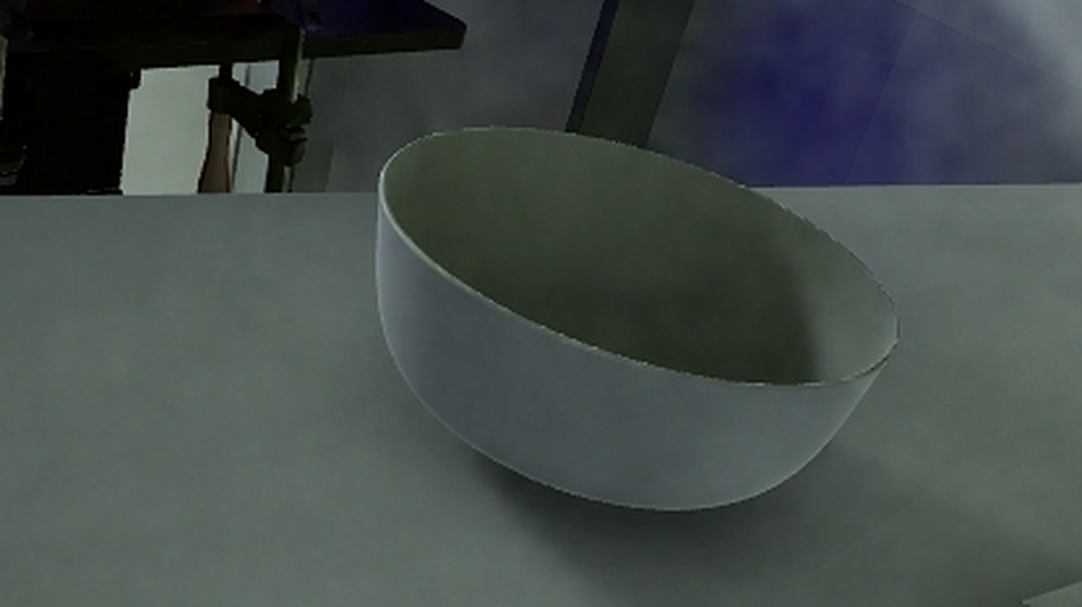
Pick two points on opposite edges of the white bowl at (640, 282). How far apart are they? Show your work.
Physical span ≈ 14.4 cm
Opposite edges: (378, 245), (854, 403)
Span in the image = √((854 - 378)² + (403 - 245)²) = 502 px
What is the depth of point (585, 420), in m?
0.337
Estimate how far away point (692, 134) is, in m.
1.965
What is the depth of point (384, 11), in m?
0.946
